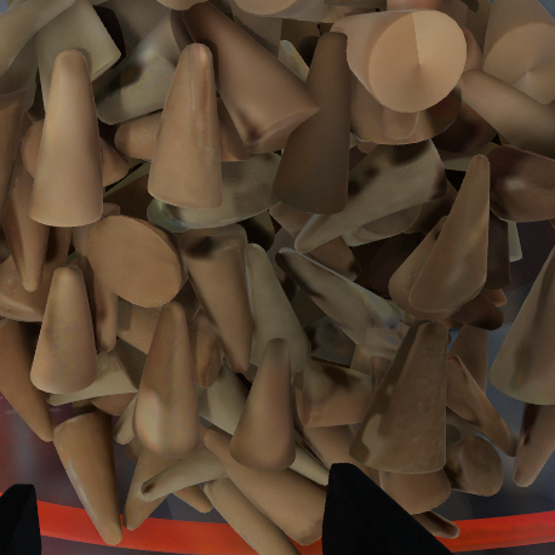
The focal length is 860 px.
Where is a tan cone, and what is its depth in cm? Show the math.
Pixel: (181, 435)
Opposite edges: (157, 323), (168, 459)
Apparent size = √((168 − 157)² + (459 − 323)²) = 136 px
Actual size ≈ 3.7 cm
Distance from the camera = focal length × actual size / apparent size = 860 × 3.7 / 136 = 23.4 cm
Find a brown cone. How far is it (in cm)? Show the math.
Pixel: (401, 401)
Opposite edges: (397, 472), (399, 346)
Apparent size = √((399 − 397)² + (472 − 346)²) = 126 px
Actual size ≈ 3.1 cm
Distance from the camera = focal length × actual size / apparent size = 860 × 3.1 / 126 = 21.2 cm
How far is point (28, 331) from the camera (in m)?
0.25
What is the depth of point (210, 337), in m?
0.23
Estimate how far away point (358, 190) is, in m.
0.21
